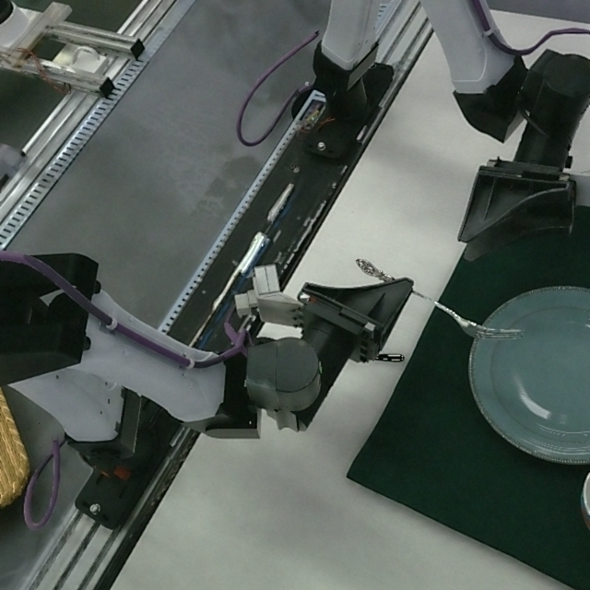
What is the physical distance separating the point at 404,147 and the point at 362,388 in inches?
15.49

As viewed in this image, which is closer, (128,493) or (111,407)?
(111,407)

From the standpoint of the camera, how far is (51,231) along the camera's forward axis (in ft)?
3.79

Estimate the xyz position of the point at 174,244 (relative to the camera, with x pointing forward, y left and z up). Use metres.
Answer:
(1.077, 0.187, 0.078)

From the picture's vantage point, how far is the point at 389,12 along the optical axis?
1.21 meters

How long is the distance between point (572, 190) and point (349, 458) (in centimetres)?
40.3

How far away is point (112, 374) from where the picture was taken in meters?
0.62

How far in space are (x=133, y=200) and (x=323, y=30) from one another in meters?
0.45

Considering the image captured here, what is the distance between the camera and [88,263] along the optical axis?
0.58m

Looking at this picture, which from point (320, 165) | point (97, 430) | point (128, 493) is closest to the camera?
point (97, 430)

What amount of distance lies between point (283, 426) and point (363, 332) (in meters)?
0.13

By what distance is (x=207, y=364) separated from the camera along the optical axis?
66.8 centimetres

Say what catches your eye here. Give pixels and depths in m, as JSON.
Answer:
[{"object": "silver fork", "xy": [489, 334], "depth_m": 0.752}]

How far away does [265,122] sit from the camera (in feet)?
3.79

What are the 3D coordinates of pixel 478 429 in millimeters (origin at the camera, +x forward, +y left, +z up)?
(822, -218, -159)

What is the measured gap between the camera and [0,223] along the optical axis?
3.963ft

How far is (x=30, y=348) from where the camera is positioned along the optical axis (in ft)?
1.75

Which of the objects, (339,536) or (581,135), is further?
(581,135)
